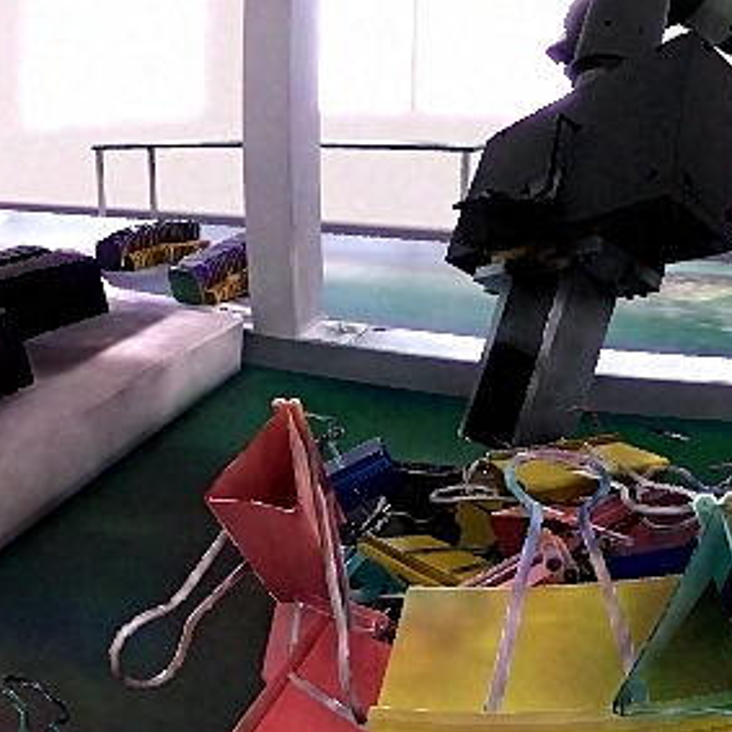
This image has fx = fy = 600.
How much further from the camera does the spot at 647,63 appear to be than the spot at 11,660 in centimetres? Format: JSON
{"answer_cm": 3.2}
What depth does the camera see the spot at 334,684 at in centimetres? Format: JSON
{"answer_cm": 9.2}
Let me know the depth of the teal binder clip near 707,510. Answer in centimetres. Format: JSON
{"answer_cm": 5.6}
Can you tell if the spot at 588,366 is closer to the camera than the spot at 554,629? Format: JSON
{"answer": false}
Can you tell if the spot at 303,63 is more than 80 cm away from the camera? Format: JSON
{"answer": false}
I'd like the distance from the camera to the spot at 596,58. Answer in centimetres. Format: JSON
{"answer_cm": 25.4}
